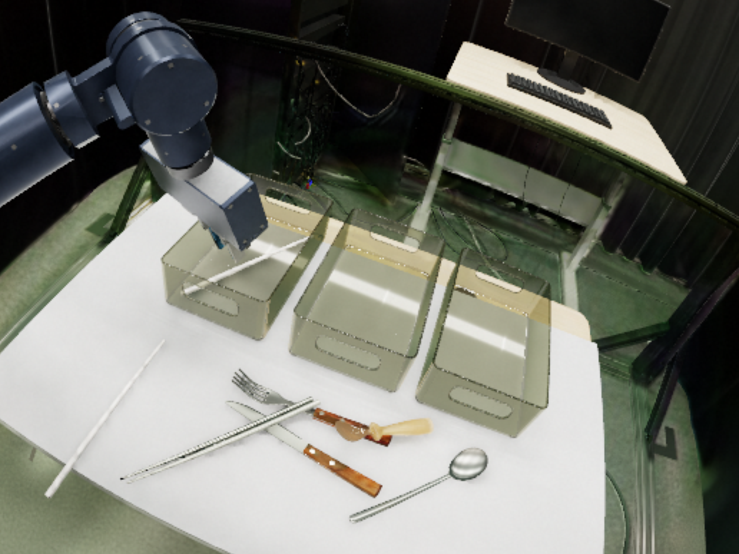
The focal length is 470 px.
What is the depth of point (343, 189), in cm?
208.5
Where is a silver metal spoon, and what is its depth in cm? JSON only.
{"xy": [467, 463], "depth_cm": 52.6}
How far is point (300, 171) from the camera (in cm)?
199.5
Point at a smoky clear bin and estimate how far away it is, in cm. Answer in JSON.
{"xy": [378, 282], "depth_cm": 72.9}
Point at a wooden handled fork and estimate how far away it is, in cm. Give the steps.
Position in the image: (268, 398)
Endpoints: (234, 376), (280, 404)
Size in the image = sqrt((280 - 234)**2 + (404 - 376)**2) = 54 px
Real size ~ 6.4 cm
Depth = focal length * real size / size in the image = 470 * 6.4 / 54 = 55.7 cm
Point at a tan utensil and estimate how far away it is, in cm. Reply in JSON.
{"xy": [378, 431], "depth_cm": 52.1}
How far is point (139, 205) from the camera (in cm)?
176.1
